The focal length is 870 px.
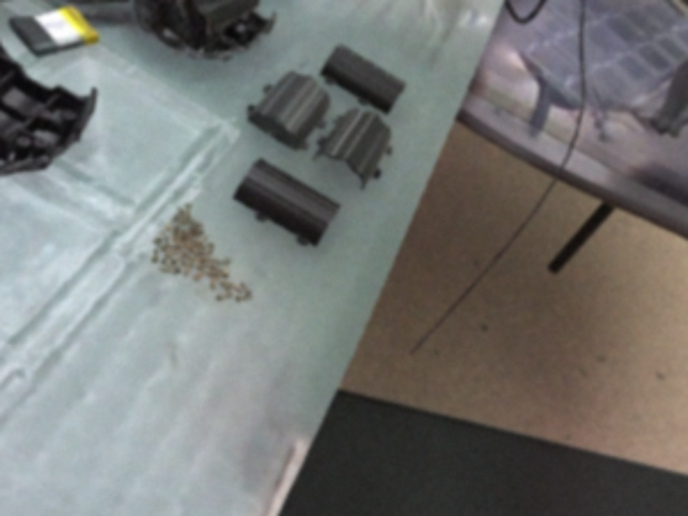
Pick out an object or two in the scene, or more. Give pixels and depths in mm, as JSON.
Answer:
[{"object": "dark grey cover", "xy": [287, 124], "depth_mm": 364}, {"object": "black cover", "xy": [340, 65], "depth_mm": 405}]

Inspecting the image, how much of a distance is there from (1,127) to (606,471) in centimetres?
73.8

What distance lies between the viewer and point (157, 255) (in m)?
0.307

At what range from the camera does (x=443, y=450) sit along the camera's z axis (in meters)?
0.822

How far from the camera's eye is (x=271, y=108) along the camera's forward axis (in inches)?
14.42

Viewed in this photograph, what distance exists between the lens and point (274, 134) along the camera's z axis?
0.366 meters

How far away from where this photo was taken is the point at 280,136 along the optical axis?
36.6 centimetres

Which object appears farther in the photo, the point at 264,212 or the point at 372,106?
the point at 372,106

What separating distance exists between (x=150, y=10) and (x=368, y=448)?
509mm

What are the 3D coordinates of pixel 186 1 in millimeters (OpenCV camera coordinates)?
(-66, -108, 370)

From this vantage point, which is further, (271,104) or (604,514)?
(604,514)

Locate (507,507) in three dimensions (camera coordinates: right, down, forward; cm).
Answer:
(15.5, 23.6, 80.7)

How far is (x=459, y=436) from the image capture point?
0.839 meters

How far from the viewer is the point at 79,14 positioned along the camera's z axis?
0.364 meters

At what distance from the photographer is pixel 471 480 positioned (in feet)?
2.663

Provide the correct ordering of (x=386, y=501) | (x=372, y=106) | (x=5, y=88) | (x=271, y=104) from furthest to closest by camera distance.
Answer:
(x=386, y=501)
(x=372, y=106)
(x=271, y=104)
(x=5, y=88)

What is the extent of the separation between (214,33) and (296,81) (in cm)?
4.0

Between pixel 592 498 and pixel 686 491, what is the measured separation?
129mm
